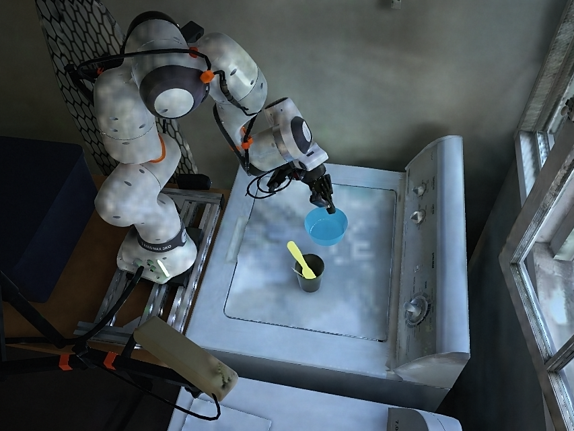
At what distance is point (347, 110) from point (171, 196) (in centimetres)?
61.2

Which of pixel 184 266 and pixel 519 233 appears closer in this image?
pixel 519 233

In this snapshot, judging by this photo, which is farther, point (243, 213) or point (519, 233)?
point (243, 213)

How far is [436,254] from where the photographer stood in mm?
1245

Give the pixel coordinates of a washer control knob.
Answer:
[412, 309]

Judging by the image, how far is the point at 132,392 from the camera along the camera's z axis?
2141 mm

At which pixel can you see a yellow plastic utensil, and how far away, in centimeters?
[306, 272], 132.8 centimeters

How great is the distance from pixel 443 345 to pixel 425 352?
1.85 inches

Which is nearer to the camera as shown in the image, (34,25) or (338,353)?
(338,353)

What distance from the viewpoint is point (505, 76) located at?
134.0 cm

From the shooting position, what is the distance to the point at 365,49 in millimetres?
1356

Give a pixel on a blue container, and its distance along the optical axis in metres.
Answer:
[328,226], 1.420 metres

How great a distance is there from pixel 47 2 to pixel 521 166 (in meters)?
1.368

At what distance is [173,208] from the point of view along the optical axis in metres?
1.234

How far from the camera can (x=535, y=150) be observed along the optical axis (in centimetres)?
140.2

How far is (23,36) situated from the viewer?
154.9 centimetres

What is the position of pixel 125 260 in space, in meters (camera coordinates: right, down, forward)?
(-0.451, 0.125, 1.384)

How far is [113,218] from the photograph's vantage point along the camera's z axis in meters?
1.066

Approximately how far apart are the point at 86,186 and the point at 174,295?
1.472 ft

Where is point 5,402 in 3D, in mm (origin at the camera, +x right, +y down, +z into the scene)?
(-1220, 808, 2145)
